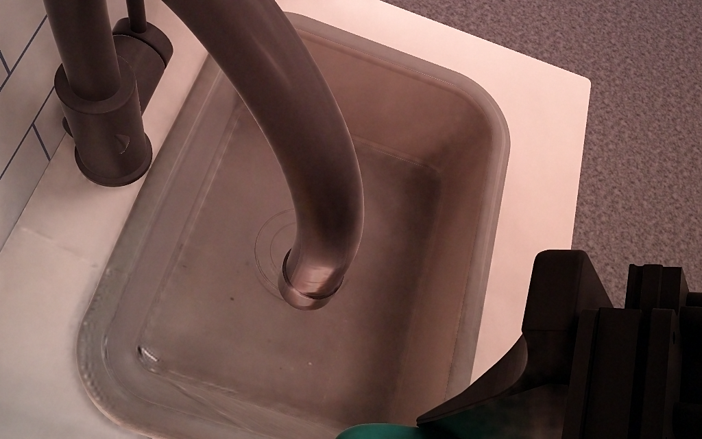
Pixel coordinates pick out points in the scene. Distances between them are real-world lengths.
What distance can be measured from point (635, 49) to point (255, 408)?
4.188ft

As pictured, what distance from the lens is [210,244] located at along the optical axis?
1.254 feet

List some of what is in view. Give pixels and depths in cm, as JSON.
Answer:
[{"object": "tap lever", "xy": [134, 27], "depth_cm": 28.9}]

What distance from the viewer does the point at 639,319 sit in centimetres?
12.2

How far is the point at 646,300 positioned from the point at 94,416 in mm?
236

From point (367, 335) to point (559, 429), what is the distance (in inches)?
7.94

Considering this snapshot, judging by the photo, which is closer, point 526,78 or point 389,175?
point 526,78

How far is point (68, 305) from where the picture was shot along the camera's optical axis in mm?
291

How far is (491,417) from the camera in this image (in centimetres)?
19.4

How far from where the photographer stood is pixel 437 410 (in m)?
0.21

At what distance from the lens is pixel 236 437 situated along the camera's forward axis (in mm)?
279

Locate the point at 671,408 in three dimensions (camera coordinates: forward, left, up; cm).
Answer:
(11.6, -5.9, -3.5)

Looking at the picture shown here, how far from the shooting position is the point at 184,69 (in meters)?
0.35

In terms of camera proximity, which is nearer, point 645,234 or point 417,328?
point 417,328

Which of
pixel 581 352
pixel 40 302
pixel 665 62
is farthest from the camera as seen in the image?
pixel 665 62

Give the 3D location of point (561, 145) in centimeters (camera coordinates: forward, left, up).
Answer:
(38.7, -12.8, 4.5)

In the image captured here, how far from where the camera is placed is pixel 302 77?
0.15 meters

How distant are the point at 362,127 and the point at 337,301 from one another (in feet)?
0.38
